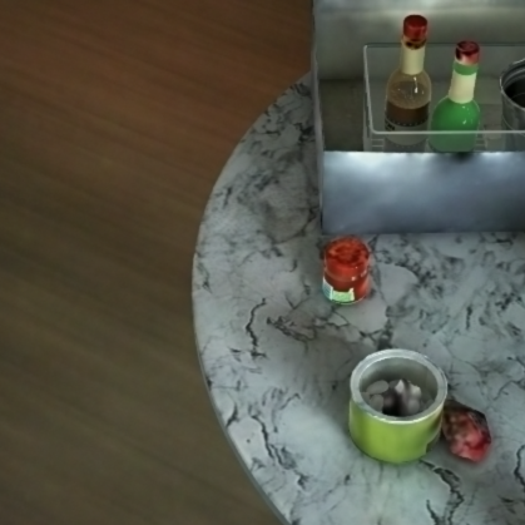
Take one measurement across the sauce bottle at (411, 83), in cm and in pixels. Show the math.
Real size ≈ 4.5 cm
Edge pixels: (388, 81), (430, 85)
Size in the image = sqrt((430 - 388)^2 + (85 - 81)^2) = 42 px
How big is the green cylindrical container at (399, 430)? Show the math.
Real size ≈ 10.4 cm
Edge pixels: (396, 463), (399, 348)
Size in the image = sqrt((399 - 396)^2 + (463 - 348)^2) = 115 px
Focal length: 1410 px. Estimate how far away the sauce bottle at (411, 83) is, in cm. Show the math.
Distance from the camera = focal length * real size / size in the image = 1410 * 4.5 / 42 = 151.1 cm
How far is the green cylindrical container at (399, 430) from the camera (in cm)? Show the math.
Distance from the camera = focal length * real size / size in the image = 1410 * 10.4 / 115 = 127.5 cm
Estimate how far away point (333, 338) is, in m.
1.374
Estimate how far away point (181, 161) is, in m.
2.695
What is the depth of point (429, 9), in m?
1.593
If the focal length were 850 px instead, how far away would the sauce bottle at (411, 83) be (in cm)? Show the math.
Distance from the camera = focal length * real size / size in the image = 850 * 4.5 / 42 = 91.1 cm
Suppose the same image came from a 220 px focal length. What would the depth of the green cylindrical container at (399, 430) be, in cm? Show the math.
Distance from the camera = focal length * real size / size in the image = 220 * 10.4 / 115 = 19.9 cm
